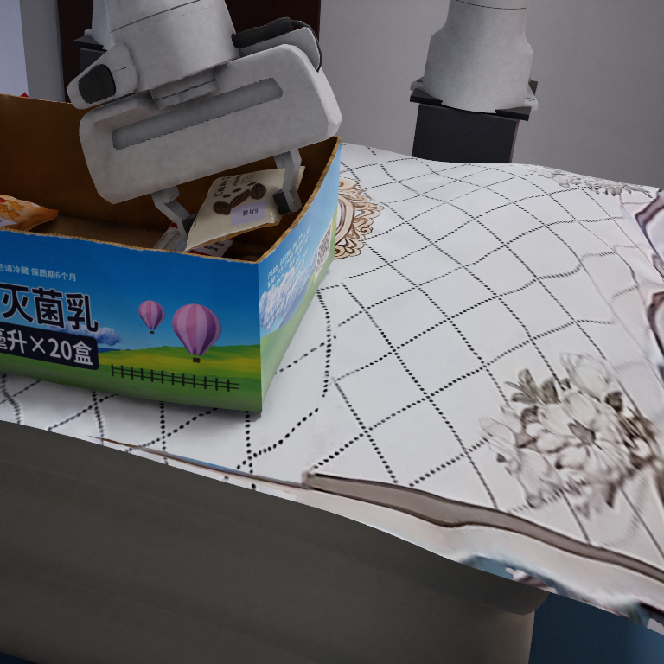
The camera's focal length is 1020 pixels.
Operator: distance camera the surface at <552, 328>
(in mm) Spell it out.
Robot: Eight hundred twenty-four millimetres
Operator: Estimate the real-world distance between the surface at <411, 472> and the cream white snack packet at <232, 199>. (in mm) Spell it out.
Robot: Two hundred eighty-two millimetres
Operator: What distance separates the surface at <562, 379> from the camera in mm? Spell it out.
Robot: Seven hundred seventy-two millimetres
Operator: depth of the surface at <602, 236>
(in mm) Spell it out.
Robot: One thousand three millimetres
